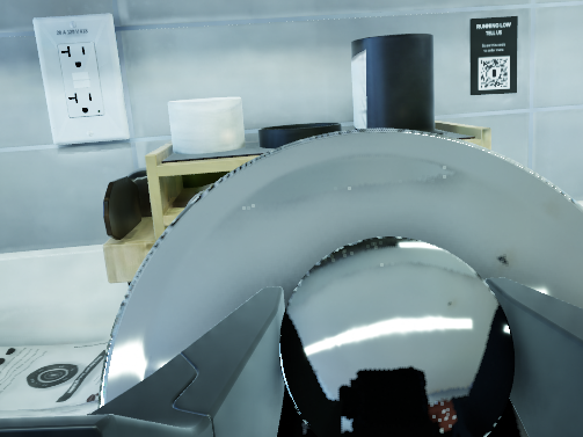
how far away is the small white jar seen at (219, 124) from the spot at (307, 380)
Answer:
13.9 inches
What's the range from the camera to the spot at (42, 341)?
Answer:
20.6 inches
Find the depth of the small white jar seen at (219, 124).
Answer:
16.7 inches
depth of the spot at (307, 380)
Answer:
3.6 inches
